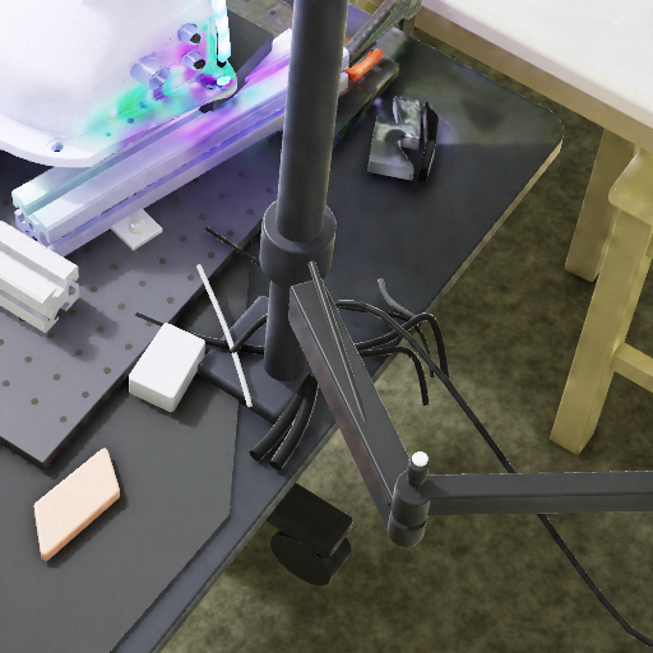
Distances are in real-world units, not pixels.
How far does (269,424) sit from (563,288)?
1.045m

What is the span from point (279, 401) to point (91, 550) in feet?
0.563

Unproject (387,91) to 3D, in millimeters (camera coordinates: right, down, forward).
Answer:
(48, -185, 1678)

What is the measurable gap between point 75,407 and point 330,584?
2.687ft

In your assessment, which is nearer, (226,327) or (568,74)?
(226,327)

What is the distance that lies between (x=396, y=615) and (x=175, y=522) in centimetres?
82.5

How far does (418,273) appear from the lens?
1.579m

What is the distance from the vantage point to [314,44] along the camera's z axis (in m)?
1.212

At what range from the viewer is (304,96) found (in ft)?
4.103

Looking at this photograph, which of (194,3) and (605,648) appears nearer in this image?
(194,3)

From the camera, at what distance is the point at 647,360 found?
7.194ft

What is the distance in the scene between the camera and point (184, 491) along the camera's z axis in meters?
1.459

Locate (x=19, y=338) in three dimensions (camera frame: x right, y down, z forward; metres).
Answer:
(-0.217, 0.009, 1.508)

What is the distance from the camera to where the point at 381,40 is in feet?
5.602

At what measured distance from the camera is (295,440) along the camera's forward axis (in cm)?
147.8

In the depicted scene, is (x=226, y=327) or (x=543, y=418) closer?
(x=226, y=327)

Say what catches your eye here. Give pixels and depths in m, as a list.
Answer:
- chair [606,328]: 2.161 m

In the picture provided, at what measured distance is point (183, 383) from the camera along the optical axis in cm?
148.8
